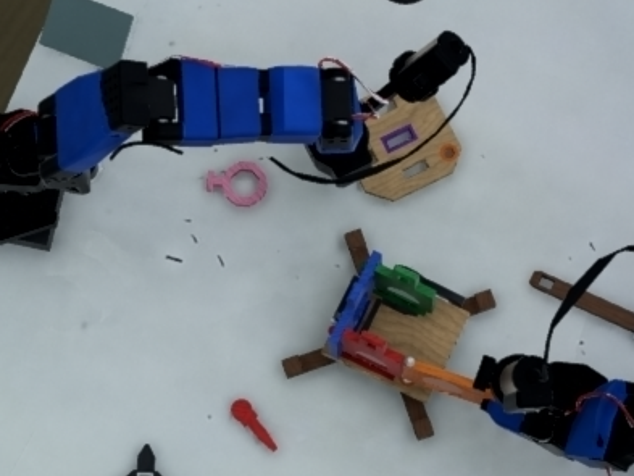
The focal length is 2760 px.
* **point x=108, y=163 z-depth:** 2.2 m
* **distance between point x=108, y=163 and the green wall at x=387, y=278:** 0.3 m
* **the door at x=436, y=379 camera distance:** 2.1 m
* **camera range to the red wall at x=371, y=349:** 2.1 m
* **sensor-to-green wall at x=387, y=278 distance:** 2.1 m
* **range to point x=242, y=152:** 2.2 m
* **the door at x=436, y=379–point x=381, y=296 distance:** 0.1 m
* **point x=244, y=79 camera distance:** 2.0 m
